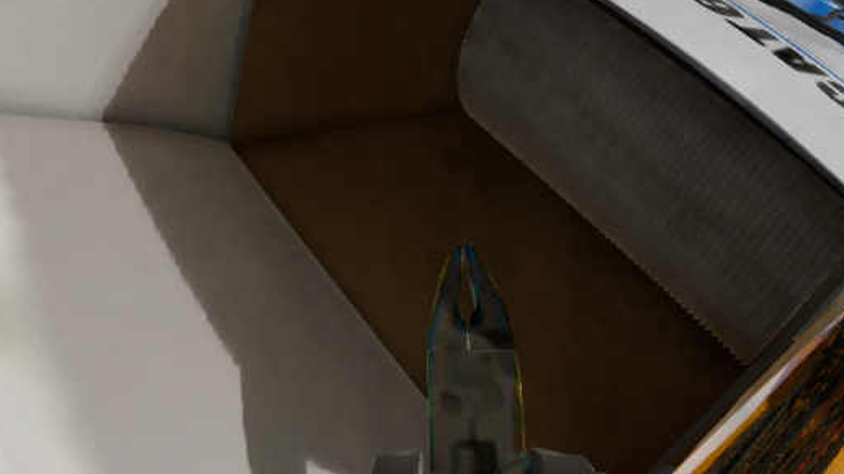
how far left right up down to get on pixel (x=311, y=321)
Left by 8 centimeters and up by 3 centimeters
How much higher or lower than the tool line is pixel (x=751, y=273), as seen by the wrist camera?
Up by 6 centimeters
Figure out whether pixel (x=751, y=273) lies left or right of the hand.
Right
Tell me how much farther the gripper must advance to line up with pixel (x=751, y=273).
16 centimeters
